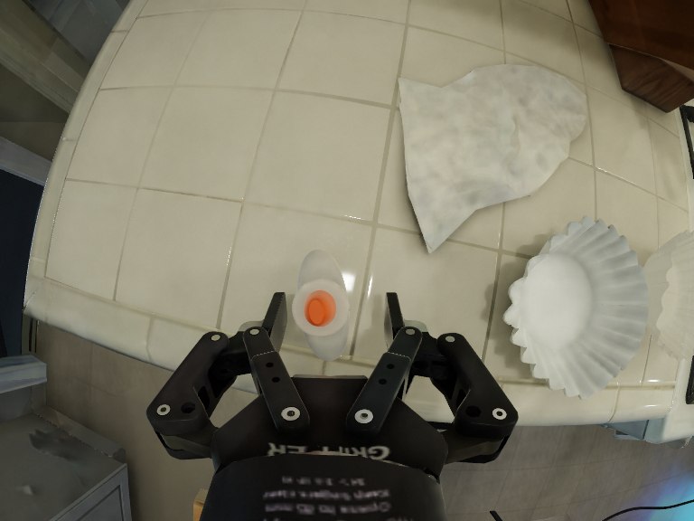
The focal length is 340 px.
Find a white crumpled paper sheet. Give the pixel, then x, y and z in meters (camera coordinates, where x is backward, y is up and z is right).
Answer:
(513,129), at (-0.269, 0.119, 0.151)

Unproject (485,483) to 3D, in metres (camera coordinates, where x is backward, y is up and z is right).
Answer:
(-1.117, -0.920, 0.573)

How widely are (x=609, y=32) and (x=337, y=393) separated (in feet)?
1.720

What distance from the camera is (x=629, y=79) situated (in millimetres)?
274

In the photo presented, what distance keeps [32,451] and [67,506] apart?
1.130ft

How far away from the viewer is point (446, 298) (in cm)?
26.9

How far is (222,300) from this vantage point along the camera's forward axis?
267 mm

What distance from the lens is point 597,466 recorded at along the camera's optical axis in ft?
3.675

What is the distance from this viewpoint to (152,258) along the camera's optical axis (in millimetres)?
268

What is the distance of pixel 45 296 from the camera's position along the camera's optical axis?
0.262 meters

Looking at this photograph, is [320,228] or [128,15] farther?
[128,15]

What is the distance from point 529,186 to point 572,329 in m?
0.139

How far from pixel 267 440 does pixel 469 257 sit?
223 millimetres

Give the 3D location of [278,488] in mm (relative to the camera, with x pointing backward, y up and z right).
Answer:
(-63, -51, -15)

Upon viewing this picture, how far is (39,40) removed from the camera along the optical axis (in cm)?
65.5

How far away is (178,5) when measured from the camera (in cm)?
29.4

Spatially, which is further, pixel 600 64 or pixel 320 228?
pixel 600 64

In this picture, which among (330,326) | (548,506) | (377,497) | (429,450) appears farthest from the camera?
(548,506)
